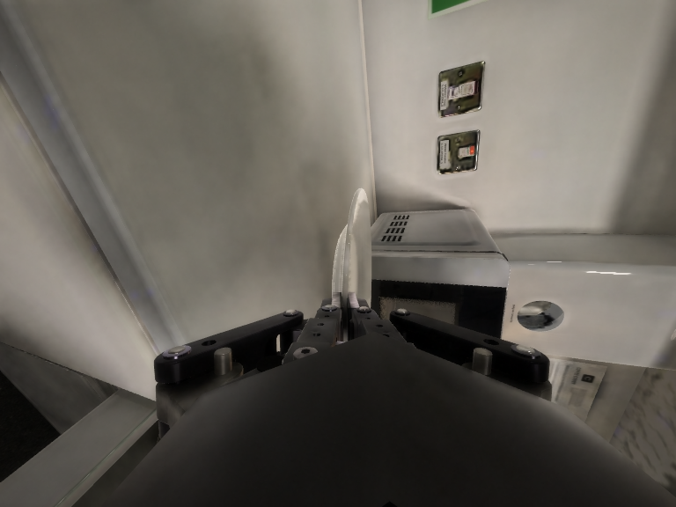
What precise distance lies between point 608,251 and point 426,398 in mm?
677

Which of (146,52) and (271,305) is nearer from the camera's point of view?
(146,52)

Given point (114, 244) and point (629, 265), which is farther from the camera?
point (629, 265)

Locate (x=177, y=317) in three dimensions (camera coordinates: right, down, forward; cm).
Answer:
(-10.4, 4.1, 15.0)

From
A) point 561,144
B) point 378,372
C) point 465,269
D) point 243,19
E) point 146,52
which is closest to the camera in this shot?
point 378,372

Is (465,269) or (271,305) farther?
(465,269)

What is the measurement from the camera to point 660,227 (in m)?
0.472

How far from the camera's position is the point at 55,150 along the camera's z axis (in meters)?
0.116

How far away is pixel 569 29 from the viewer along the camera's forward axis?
410 millimetres

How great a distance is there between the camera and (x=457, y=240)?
1.280ft

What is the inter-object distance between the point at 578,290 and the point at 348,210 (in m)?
0.473

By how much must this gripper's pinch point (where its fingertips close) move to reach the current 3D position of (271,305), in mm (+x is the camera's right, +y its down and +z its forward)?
(-73, 16, 76)

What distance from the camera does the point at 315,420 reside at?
0.020 m

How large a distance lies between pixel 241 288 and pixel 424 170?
536mm

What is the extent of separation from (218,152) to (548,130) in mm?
620

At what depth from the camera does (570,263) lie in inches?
17.52

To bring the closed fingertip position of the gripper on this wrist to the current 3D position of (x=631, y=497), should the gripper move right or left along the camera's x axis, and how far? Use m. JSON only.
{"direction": "right", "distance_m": 0.016}

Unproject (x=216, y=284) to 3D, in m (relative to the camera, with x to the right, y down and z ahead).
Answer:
(-0.093, 0.024, 0.177)

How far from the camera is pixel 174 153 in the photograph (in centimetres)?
14.7

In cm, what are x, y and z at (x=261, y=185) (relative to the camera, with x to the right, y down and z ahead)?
(-7.3, -6.5, 22.2)

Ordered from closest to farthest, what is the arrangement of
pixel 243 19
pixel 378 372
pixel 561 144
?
pixel 378 372, pixel 243 19, pixel 561 144

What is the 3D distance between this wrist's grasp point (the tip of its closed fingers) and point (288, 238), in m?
0.130

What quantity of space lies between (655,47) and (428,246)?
498 millimetres

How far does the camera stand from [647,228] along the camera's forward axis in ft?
1.573

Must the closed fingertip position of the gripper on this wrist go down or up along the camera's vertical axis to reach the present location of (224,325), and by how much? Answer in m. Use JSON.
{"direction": "down", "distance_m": 0.020}

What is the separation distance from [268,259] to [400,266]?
22.0 centimetres

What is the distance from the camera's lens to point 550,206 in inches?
20.48
